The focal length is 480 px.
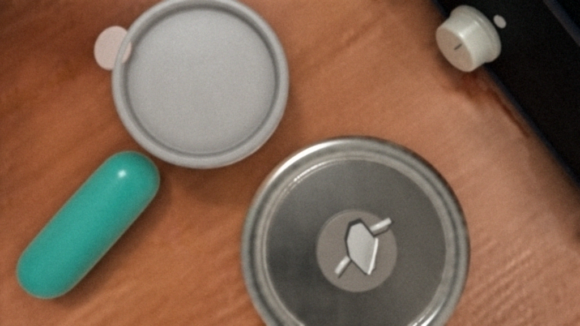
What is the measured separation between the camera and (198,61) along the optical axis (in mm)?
184

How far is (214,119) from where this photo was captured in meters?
0.183

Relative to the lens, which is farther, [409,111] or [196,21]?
[409,111]

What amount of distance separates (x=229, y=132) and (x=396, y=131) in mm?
79

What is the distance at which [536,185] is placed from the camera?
0.216 metres

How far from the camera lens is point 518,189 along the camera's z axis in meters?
0.216

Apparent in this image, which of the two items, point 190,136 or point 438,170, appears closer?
point 190,136

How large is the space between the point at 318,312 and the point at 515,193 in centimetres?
10.4

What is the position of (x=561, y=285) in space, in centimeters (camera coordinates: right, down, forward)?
(12.2, 5.5, 21.4)

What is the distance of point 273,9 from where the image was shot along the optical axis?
0.217 m

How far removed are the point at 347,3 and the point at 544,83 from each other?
0.295 feet

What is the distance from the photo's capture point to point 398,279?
21.0 centimetres

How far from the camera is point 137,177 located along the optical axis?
190mm

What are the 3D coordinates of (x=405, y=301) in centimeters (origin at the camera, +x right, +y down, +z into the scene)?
(5.1, 6.1, 21.0)

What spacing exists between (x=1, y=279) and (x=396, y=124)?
0.189 meters

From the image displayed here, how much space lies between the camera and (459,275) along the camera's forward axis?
0.211 m

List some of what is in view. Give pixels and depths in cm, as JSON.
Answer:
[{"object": "teal capsule-shaped toy", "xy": [103, 222], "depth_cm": 18.8}, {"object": "silver cover", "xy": [360, 235], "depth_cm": 20.8}, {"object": "stove knob", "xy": [464, 39], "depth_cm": 18.7}]
